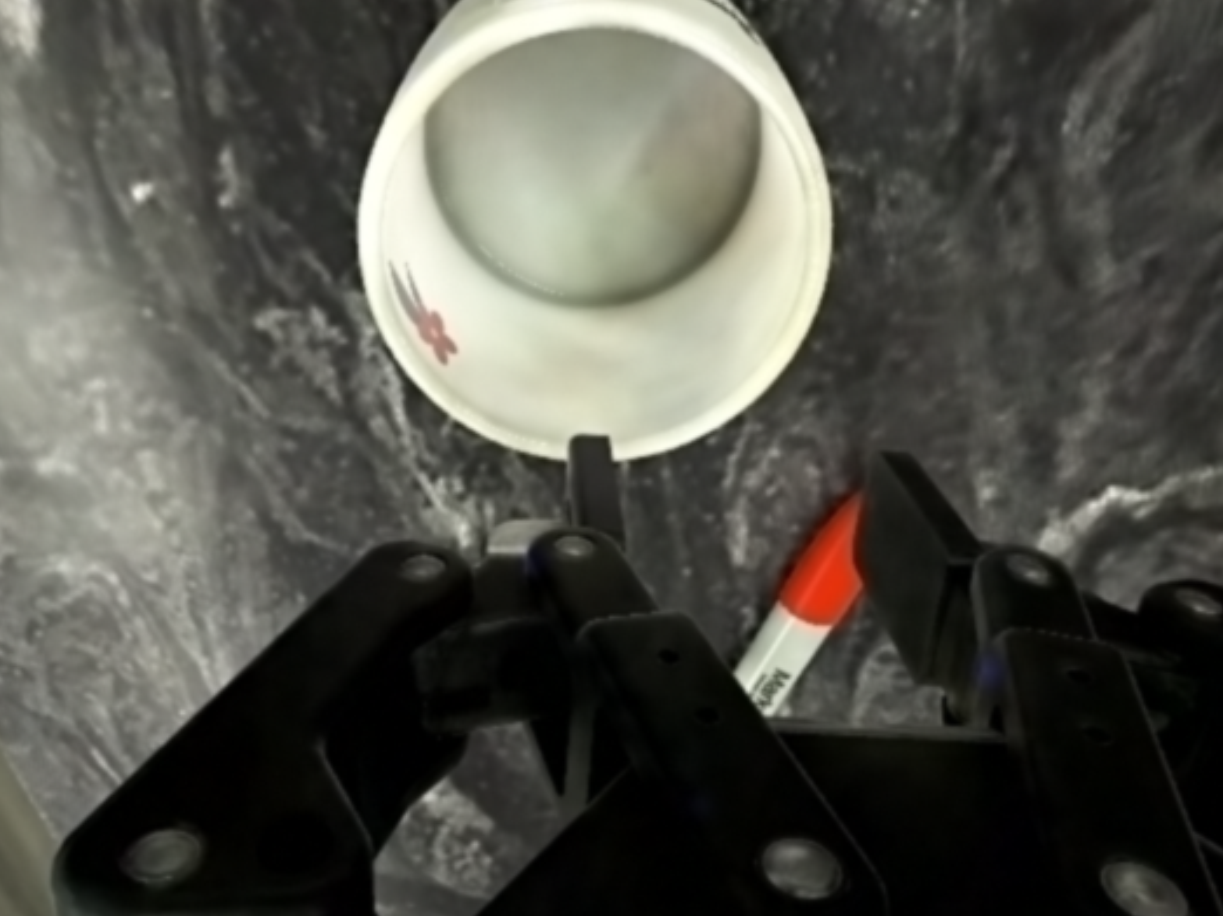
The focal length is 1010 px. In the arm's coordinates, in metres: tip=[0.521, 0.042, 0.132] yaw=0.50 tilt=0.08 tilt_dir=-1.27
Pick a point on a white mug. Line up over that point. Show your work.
White mug: pixel (607, 115)
Spot straight below the gripper: (675, 254)
Error right in the image ≈ -0.022 m
Error up in the image ≈ 0.037 m
Image right, in the arm's axes = (cos(yaw), sin(yaw)) = (cos(0.50), sin(0.50)) = (0.878, 0.479)
Image up, in the arm's axes = (-sin(yaw), cos(yaw)) = (-0.479, 0.878)
Move = error right · image right + error up · image up = -0.022 · (0.878, 0.479) + 0.037 · (-0.479, 0.878) = (-0.037, 0.022) m
Goal = tip + move = (0.521, 0.042) + (-0.037, 0.022) = (0.484, 0.064) m
Length of the move = √((-0.037)² + 0.022²) = 0.043 m
Lined up already (within 0.02 m)? 0.043 ≥ 0.02, so no
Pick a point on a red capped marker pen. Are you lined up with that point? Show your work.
Red capped marker pen: pixel (781, 647)
Spot straight below the gripper: (675, 254)
Error right in the image ≈ 0.049 m
Error up in the image ≈ -0.131 m
Image right, in the arm's axes = (cos(yaw), sin(yaw)) = (cos(0.50), sin(0.50)) = (0.878, 0.479)
Image up, in the arm's axes = (-sin(yaw), cos(yaw)) = (-0.479, 0.878)
Move = error right · image right + error up · image up = 0.049 · (0.878, 0.479) + (-0.131) · (-0.479, 0.878) = (0.106, -0.092) m
Goal = tip + move = (0.521, 0.042) + (0.106, -0.092) = (0.627, -0.050) m
Length of the move = √(0.106² + (-0.092)²) = 0.140 m
Lined up (within 0.02 m)? 0.140 ≥ 0.02, so no
